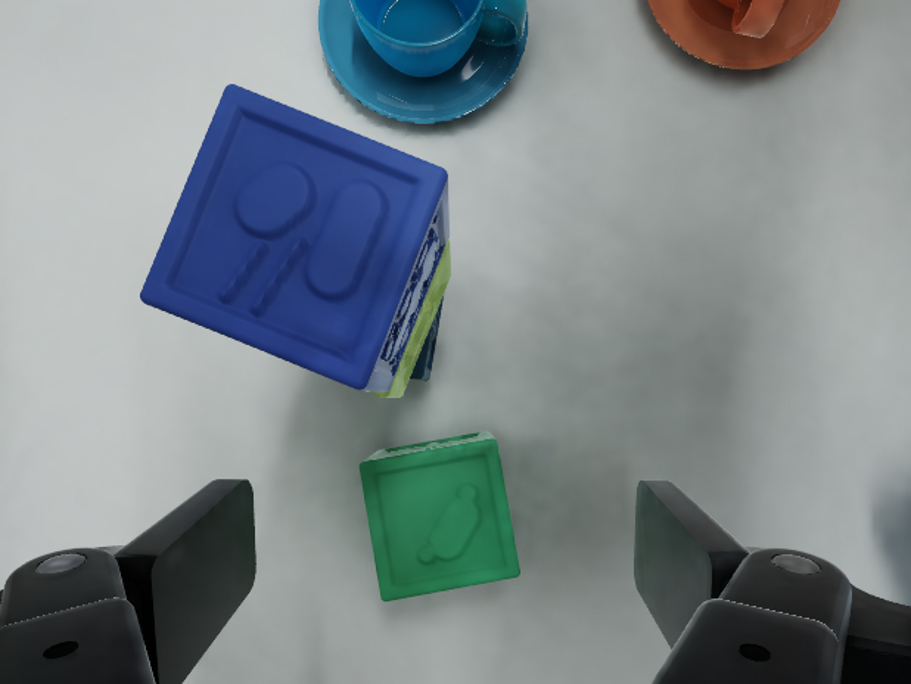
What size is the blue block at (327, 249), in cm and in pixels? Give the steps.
Real span ≈ 6.3 cm
Edge pixels: (182, 191), (428, 290)
Apparent span = √((428 − 182)² + (290 − 191)²) = 265 px
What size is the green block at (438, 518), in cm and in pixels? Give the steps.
Real span ≈ 5.8 cm
Edge pixels: (425, 442), (451, 589)
Apparent span = √((451 − 425)² + (589 − 442)²) = 149 px
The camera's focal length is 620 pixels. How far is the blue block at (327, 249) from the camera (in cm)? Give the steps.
Distance = focal length × real span ÷ apparent span = 620 × 6.3 ÷ 265 = 14.7 cm
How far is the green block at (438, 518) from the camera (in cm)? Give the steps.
Distance = focal length × real span ÷ apparent span = 620 × 5.8 ÷ 149 = 24.1 cm
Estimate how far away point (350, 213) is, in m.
0.14
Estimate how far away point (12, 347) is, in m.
0.29
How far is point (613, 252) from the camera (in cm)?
29.6
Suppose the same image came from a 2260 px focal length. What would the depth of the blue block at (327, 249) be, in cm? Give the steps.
Distance = focal length × real span ÷ apparent span = 2260 × 6.3 ÷ 265 = 53.7 cm
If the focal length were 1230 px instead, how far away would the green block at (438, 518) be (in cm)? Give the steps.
Distance = focal length × real span ÷ apparent span = 1230 × 5.8 ÷ 149 = 47.9 cm
